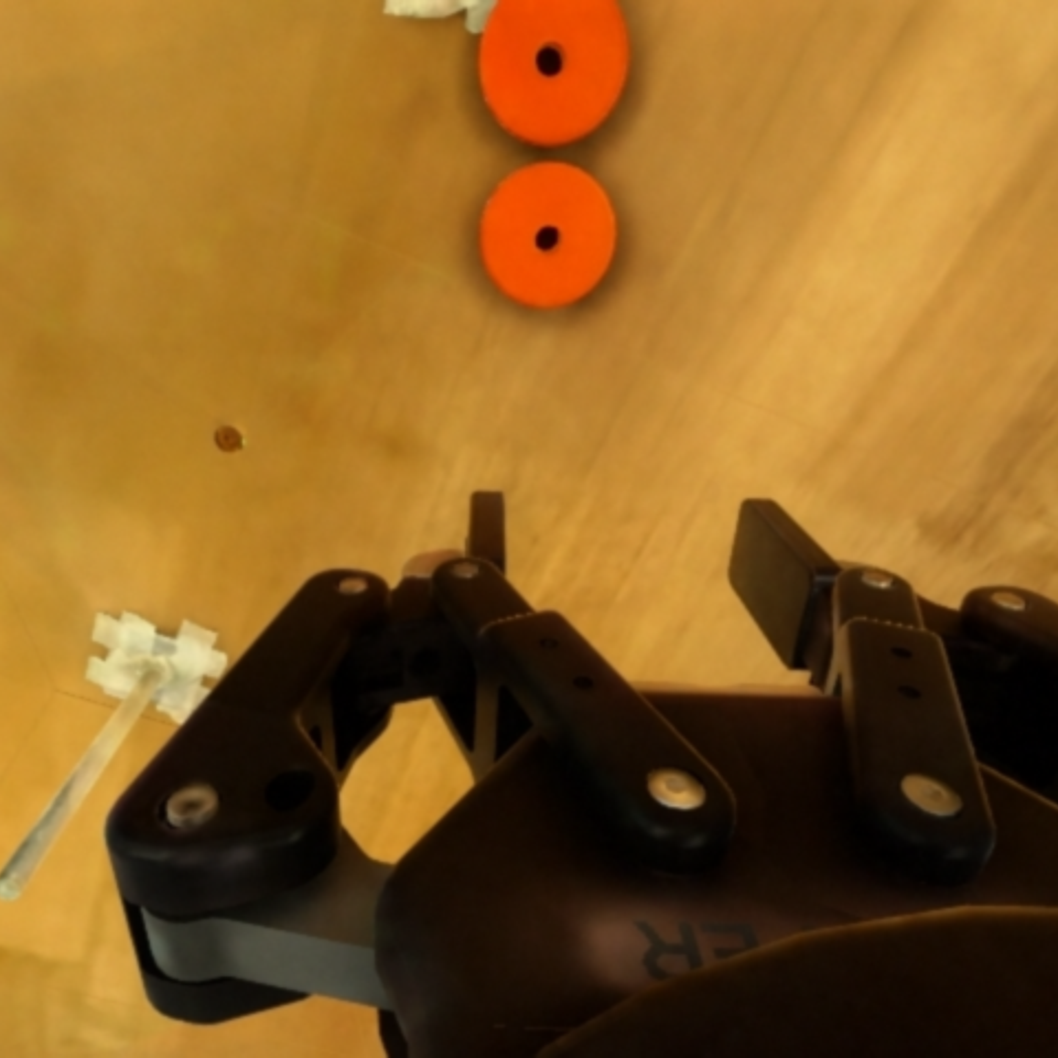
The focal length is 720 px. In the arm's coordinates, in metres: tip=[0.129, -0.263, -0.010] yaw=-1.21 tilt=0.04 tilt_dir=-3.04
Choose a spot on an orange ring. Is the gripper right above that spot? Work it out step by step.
Orange ring: at (505, 258)
Going straight down, the gripper lands at: (582, 430)
Error right in the image ≈ -0.027 m
Error up in the image ≈ 0.052 m
Image right, in the arm's axes = (cos(yaw), sin(yaw)) = (cos(-1.21), sin(-1.21)) = (0.353, -0.936)
Image up, in the arm's axes = (-sin(yaw), cos(yaw)) = (0.936, 0.353)
Move = error right * image right + error up * image up = -0.027 * (0.353, -0.936) + 0.052 * (0.936, 0.353) = (0.039, 0.044) m
Target = tip + move = (0.129, -0.263) + (0.039, 0.044) = (0.168, -0.219) m
Length of the move = sqrt(0.039^2 + 0.044^2) = 0.059 m
Lined up (within 0.02 m)? 0.059 >= 0.02, so no
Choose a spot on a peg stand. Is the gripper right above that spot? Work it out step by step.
Peg stand: at (168, 666)
Going straight down, the gripper lands at: (582, 430)
Error right in the image ≈ -0.147 m
Error up in the image ≈ -0.096 m
Image right, in the arm's axes = (cos(yaw), sin(yaw)) = (cos(-1.21), sin(-1.21)) = (0.353, -0.936)
Image up, in the arm's axes = (-sin(yaw), cos(yaw)) = (0.936, 0.353)
Move = error right * image right + error up * image up = -0.147 * (0.353, -0.936) + (-0.096) * (0.936, 0.353) = (-0.142, 0.104) m
Target = tip + move = (0.129, -0.263) + (-0.142, 0.104) = (-0.013, -0.159) m
Length of the move = sqrt((-0.142)^2 + 0.104^2) = 0.176 m
Lined up (within 0.02 m)? 0.176 >= 0.02, so no
